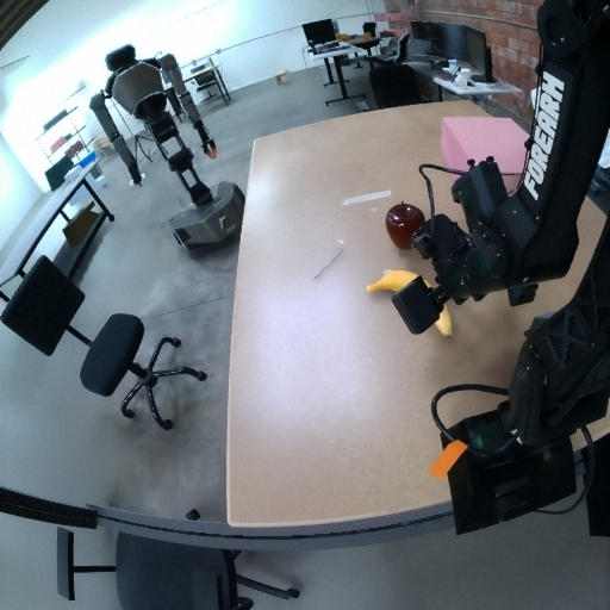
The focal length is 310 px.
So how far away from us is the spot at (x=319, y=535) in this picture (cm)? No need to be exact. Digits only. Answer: 33
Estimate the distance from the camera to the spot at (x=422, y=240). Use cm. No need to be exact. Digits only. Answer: 34
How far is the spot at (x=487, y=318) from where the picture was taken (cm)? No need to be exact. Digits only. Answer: 44
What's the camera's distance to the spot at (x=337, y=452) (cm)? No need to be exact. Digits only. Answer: 39
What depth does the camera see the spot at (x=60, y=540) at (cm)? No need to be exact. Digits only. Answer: 57
